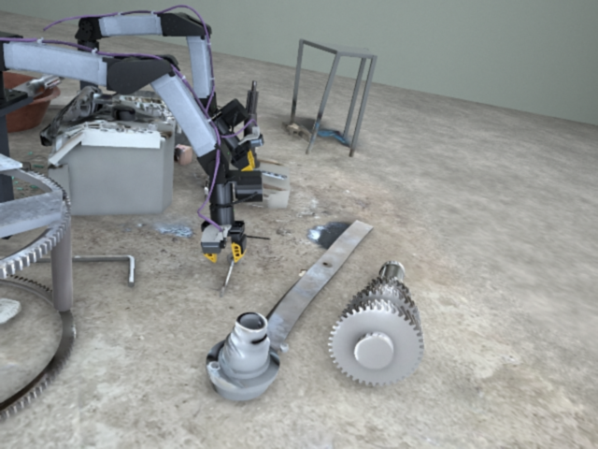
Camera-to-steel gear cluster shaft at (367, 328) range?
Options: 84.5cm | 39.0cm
84.5cm

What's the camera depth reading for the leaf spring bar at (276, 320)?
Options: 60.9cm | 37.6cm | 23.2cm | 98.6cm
98.6cm

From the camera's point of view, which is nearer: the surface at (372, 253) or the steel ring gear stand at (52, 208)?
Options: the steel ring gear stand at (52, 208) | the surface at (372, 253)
the steel ring gear stand at (52, 208)

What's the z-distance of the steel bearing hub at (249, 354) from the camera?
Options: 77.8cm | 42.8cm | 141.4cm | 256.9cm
77.8cm

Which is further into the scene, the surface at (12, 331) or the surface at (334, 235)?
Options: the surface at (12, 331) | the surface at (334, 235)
the surface at (334, 235)

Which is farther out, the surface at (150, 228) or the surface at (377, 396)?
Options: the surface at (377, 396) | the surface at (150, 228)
the surface at (150, 228)

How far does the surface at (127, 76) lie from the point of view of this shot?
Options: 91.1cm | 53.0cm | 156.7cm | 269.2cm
91.1cm

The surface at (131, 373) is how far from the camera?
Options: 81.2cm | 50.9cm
81.2cm

